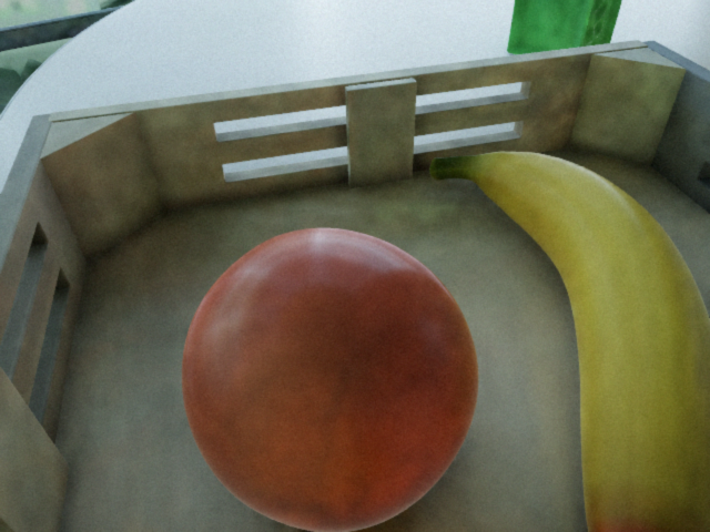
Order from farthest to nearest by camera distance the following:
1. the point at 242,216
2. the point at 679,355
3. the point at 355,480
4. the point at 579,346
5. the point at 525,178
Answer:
the point at 242,216, the point at 525,178, the point at 579,346, the point at 679,355, the point at 355,480

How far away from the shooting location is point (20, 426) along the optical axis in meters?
0.137

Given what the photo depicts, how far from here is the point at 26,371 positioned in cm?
15.8

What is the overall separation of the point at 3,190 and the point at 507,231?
0.189 meters

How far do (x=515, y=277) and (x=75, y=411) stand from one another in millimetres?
161

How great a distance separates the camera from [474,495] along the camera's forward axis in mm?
153

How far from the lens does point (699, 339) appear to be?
0.479 feet

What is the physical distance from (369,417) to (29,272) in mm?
133

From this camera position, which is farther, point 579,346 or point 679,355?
point 579,346

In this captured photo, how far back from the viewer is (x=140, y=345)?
0.645ft

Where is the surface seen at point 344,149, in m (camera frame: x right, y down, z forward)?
(-0.006, -0.064, 0.307)

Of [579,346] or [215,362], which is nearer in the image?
[215,362]

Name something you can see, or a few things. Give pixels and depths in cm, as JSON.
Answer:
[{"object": "reddish-orange fruit", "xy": [300, 421], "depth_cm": 10.6}]

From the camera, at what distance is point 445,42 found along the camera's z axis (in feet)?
1.393

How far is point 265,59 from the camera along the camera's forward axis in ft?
1.337

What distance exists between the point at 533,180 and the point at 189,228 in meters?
0.145

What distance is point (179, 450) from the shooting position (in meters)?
0.166

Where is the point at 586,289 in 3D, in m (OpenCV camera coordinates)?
(0.070, 0.007, 0.170)
